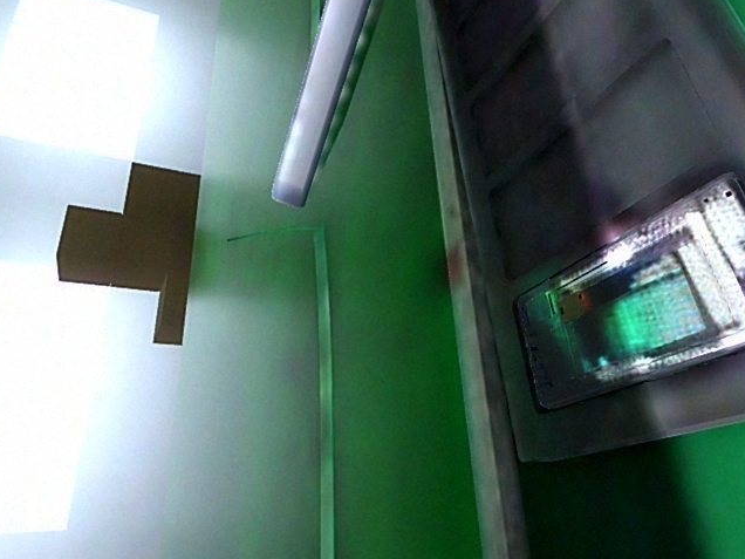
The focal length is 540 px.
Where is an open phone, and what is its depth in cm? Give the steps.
Pixel: (667, 301)
Opposite edges: (615, 240), (680, 369)
Apparent size = √((680 - 615)² + (369 - 240)²) = 144 px
Physical size ≈ 8.0 cm
Distance = focal length · physical size / apparent size = 540 · 8.0 / 144 = 30.0 cm
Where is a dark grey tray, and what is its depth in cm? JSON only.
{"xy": [544, 22], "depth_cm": 42.1}
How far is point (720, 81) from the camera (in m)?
0.280
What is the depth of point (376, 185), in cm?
69.0
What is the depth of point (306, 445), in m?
0.771
